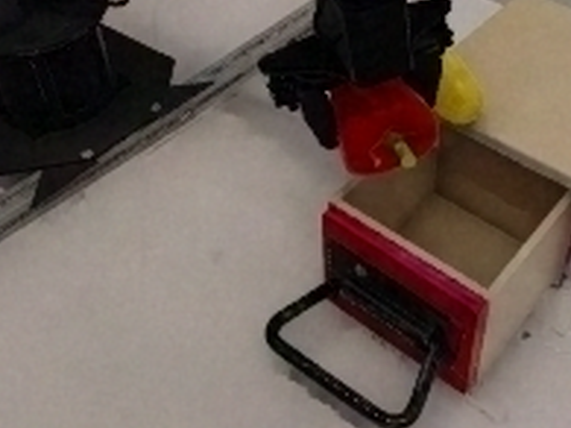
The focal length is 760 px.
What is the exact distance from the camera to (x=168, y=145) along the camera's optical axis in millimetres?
618

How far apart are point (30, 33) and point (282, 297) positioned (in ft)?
0.813

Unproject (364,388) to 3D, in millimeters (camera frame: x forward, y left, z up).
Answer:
(465, -49, -102)

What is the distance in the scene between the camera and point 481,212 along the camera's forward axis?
52.6 cm

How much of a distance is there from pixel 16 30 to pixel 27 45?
2.0 cm

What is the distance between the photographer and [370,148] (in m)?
0.380

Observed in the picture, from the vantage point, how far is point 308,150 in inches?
23.64

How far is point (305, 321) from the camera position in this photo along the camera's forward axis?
1.639 ft

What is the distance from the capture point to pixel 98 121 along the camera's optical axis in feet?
1.980

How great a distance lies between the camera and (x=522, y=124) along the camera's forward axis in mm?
451

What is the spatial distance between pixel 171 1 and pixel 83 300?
345 mm

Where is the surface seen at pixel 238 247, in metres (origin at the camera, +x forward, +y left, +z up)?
(0.544, 0.030, -0.022)

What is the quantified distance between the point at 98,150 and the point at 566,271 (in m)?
0.343

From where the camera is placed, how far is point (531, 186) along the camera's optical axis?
1.550 feet

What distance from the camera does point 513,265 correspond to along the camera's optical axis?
15.90 inches

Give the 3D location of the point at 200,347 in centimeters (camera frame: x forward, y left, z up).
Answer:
(49.5, 4.9, -8.0)
